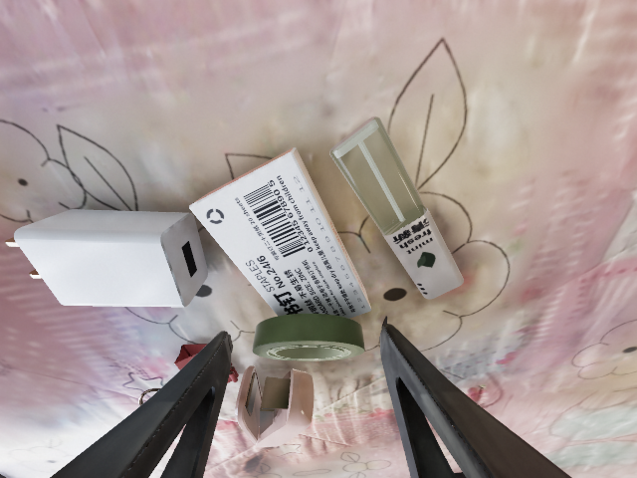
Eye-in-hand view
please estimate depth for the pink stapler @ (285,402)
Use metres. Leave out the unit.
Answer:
0.114
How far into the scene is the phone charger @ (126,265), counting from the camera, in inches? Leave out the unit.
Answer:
2.6
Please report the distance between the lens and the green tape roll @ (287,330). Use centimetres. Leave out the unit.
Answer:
7.7
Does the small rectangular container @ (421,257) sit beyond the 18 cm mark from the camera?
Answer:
no
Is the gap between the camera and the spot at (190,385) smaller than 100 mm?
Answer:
yes
